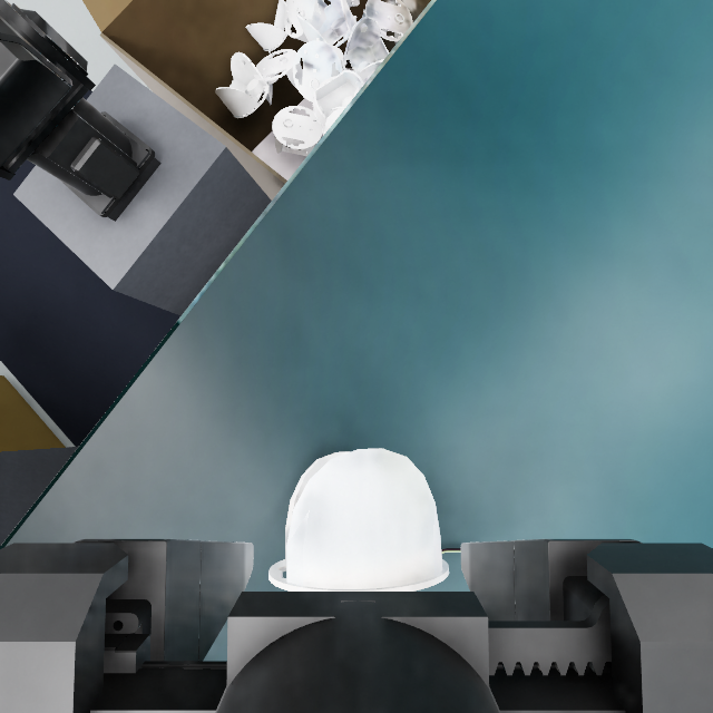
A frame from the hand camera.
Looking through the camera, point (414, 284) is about 291 mm away.
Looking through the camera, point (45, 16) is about 1440 mm away.
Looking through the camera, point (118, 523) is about 313 mm away.
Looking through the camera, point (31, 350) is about 1261 mm away.
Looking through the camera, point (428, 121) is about 305 mm away.
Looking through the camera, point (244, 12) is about 773 mm away.
